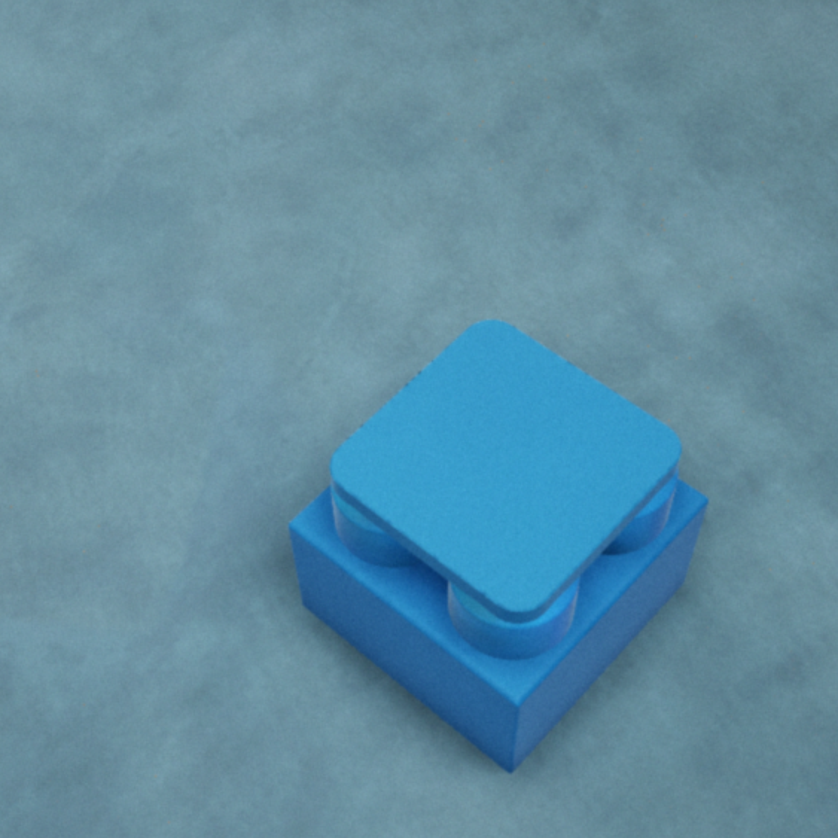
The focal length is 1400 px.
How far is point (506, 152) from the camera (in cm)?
40.2
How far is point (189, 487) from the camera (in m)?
0.350
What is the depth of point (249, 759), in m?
0.310
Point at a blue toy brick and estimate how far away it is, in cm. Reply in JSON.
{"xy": [517, 503], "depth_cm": 27.2}
